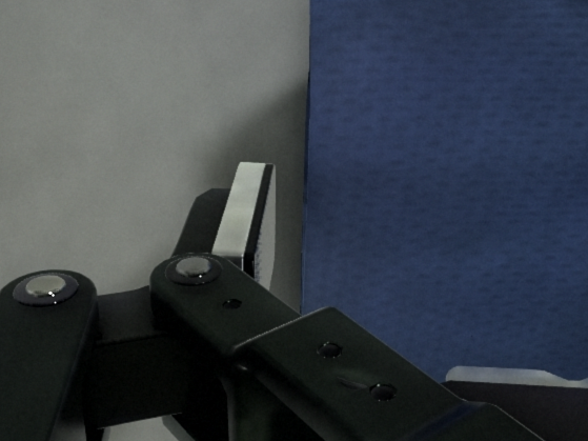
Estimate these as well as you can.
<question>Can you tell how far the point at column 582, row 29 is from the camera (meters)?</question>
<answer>0.143</answer>
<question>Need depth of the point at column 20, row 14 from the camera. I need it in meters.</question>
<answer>0.174</answer>
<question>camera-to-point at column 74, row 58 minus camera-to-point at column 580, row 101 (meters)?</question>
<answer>0.027</answer>
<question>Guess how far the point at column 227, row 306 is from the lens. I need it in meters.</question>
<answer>0.107</answer>
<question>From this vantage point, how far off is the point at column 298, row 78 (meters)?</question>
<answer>0.176</answer>
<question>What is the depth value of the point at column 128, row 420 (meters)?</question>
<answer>0.114</answer>
